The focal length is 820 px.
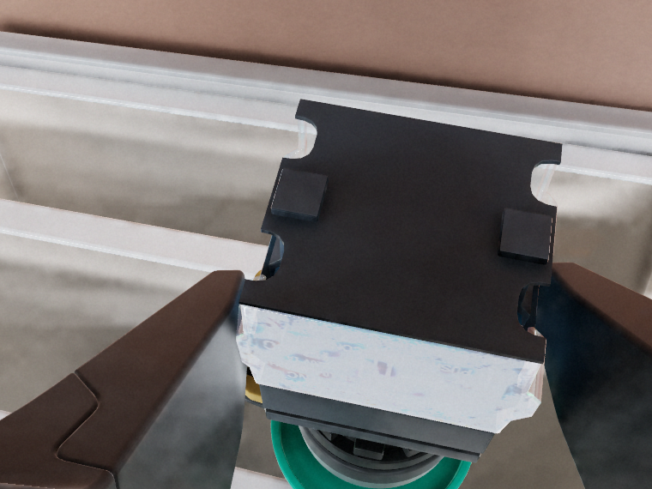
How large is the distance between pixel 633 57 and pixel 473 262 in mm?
184

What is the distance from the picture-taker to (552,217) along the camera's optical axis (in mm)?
93

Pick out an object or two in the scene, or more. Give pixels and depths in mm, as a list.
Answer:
- green button [382, 341]: 88 mm

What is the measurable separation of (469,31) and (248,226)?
0.373 feet

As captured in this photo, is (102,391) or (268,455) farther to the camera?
(268,455)

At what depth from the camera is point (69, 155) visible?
317 millimetres

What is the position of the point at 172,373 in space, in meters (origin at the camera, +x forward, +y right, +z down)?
(0.075, -0.014, 0.012)

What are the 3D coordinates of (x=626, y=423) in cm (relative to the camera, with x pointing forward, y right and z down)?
(8.4, 3.1, 1.8)

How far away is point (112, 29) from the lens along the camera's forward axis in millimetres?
302

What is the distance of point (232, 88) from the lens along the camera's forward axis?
0.277 m

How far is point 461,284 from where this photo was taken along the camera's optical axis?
0.290 ft

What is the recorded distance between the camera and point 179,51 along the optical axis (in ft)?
0.981

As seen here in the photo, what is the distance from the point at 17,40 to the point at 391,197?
0.805 feet

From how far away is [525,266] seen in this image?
90 mm

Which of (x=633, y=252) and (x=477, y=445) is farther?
(x=633, y=252)

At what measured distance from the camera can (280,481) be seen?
17.1cm

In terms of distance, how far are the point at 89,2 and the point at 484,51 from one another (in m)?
0.144

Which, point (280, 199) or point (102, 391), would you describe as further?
point (280, 199)
